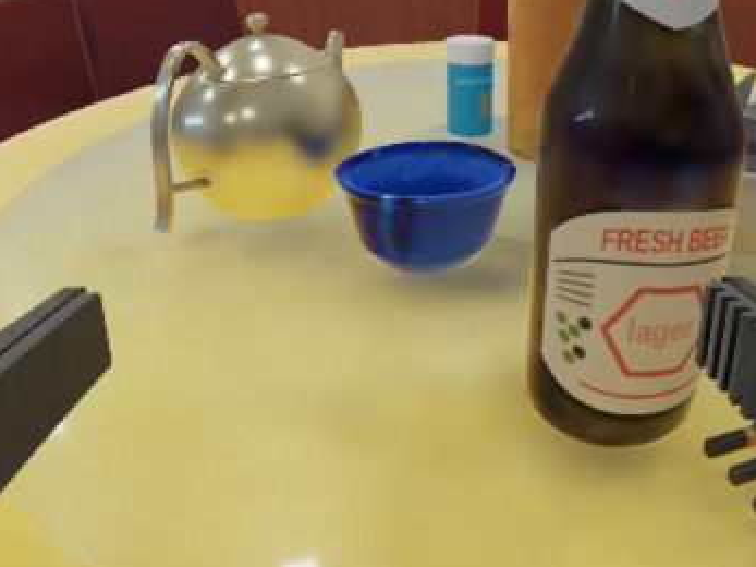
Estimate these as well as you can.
How wide must the gripper open to fit around the blue round container in mm? Leave out the unit.

82

closest to cam between the brown beer bottle at (606, 136) and the metal teapot?

brown beer bottle

How much is the distance from the blue round container at (445, 230) to the brown beer bottle at (606, 136) in mm? Leave out the unit.

165

i need the depth for the blue round container
In mm, please. Leave out the unit.

361

